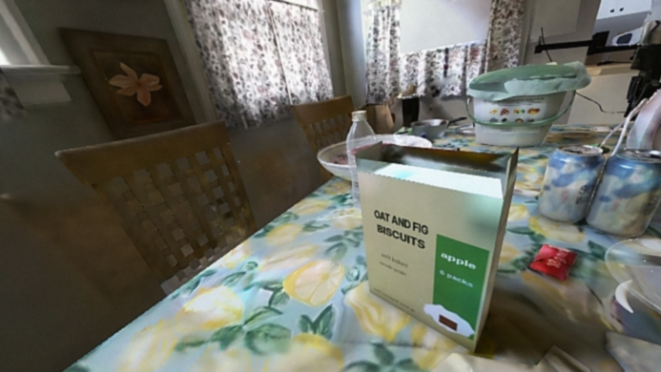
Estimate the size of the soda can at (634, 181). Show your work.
Actual size: about 13.1 cm
Edges: (613, 235), (647, 149)
Size in pixels = sqrt((647 - 613)^2 + (235 - 149)^2) = 92 px
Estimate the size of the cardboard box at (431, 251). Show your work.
Actual size: about 19.1 cm
Edges: (428, 326), (437, 148)
Size in pixels = sqrt((437 - 428)^2 + (326 - 148)^2) = 178 px
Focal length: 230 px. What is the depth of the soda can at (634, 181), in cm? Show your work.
Distance from the camera = focal length * actual size / size in pixels = 230 * 13.1 / 92 = 32.8 cm
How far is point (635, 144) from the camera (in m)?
0.41
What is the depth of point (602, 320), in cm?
24.8
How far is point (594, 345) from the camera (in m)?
0.23
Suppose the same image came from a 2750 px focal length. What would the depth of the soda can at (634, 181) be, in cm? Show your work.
Distance from the camera = focal length * actual size / size in pixels = 2750 * 13.1 / 92 = 391.6 cm
